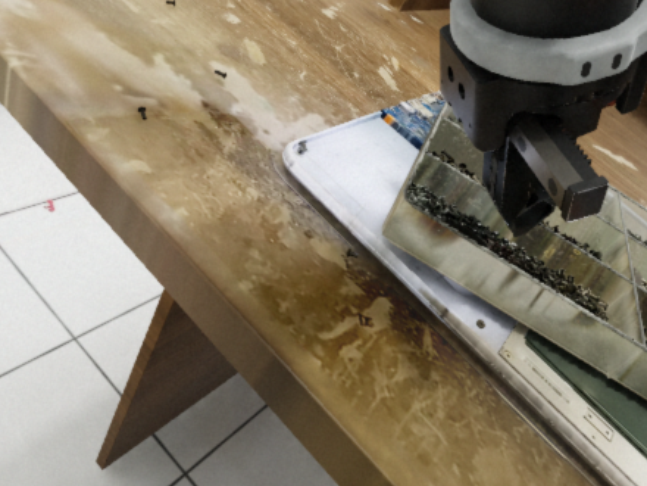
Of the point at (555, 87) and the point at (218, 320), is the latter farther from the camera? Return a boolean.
True

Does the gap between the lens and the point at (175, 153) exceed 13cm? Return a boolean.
True

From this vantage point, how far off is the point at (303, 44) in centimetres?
38.7

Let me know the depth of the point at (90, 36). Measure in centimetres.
28.8

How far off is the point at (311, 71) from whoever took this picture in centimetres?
36.5

